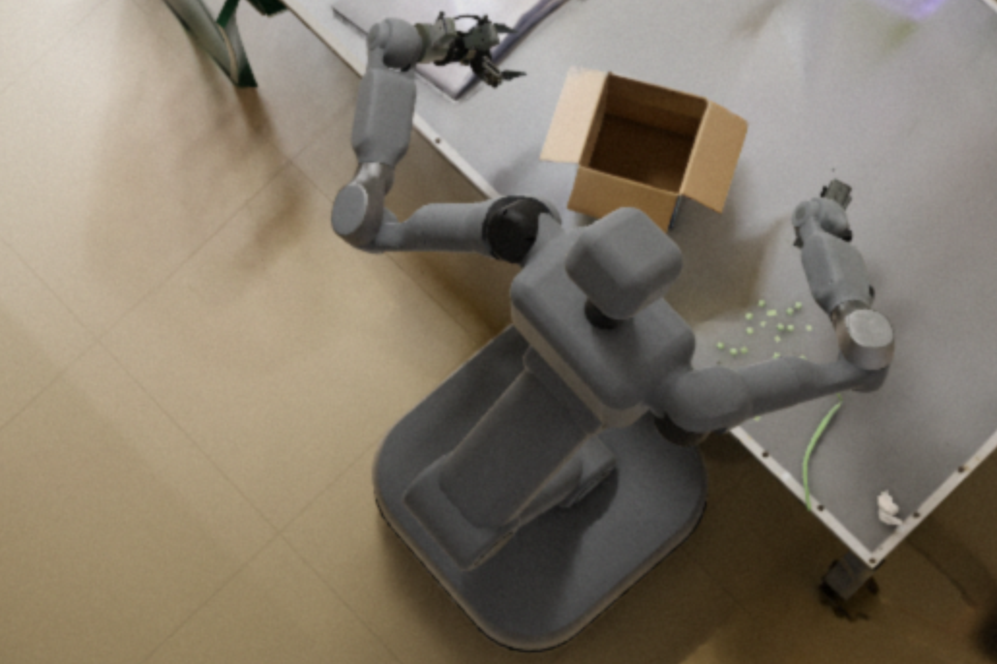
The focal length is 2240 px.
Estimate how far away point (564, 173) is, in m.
4.551
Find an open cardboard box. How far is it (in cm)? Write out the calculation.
Location: (678, 146)
Edge pixels: (549, 129), (731, 180)
Size in the image = √((731 − 549)² + (180 − 129)²) = 189 px
Physical size ≈ 36.3 cm
Distance from the camera = focal length × physical size ÷ size in the image = 2240 × 36.3 ÷ 189 = 430.2 cm
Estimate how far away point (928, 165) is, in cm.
447.4
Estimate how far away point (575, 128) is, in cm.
433.9
